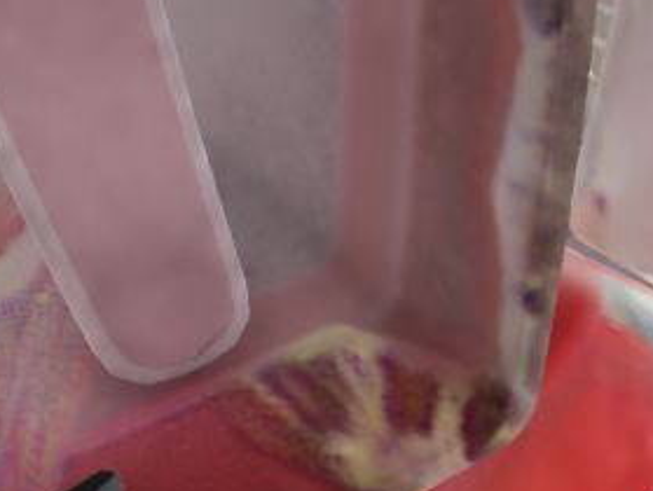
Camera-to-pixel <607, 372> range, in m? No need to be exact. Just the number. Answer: 0.22
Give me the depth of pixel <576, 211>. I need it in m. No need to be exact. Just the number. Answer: 0.31
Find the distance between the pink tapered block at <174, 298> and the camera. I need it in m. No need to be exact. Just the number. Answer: 0.18
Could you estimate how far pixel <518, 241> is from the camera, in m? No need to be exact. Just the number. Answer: 0.16
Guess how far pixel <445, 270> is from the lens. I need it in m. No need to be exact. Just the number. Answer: 0.18
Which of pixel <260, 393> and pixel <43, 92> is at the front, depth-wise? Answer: pixel <43, 92>
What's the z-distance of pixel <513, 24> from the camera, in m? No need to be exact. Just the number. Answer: 0.15
